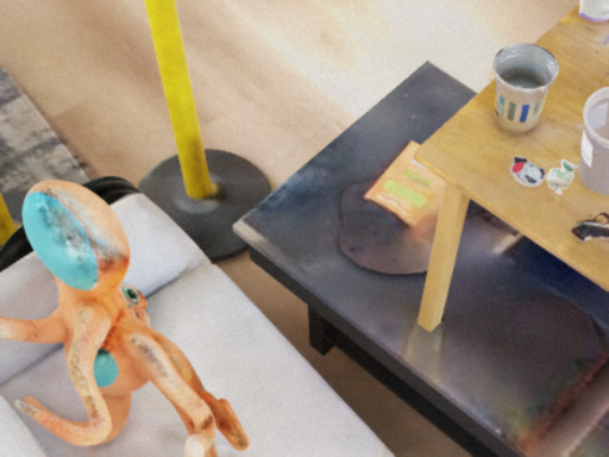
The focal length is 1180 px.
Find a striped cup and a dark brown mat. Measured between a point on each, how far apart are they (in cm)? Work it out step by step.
Striped cup: pixel (529, 104), depth ≈ 181.0 cm
Dark brown mat: pixel (399, 223), depth ≈ 242.9 cm
Difference across the image ≈ 23.5 cm
Depth difference = 242.9 - 181.0 = 61.9 cm
Distance = √(difference across the image² + depth difference²) = √(23.5² + 61.9²) = 66.2 cm
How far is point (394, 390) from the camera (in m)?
2.550
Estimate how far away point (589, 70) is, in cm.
195.3
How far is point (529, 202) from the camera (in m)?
1.801
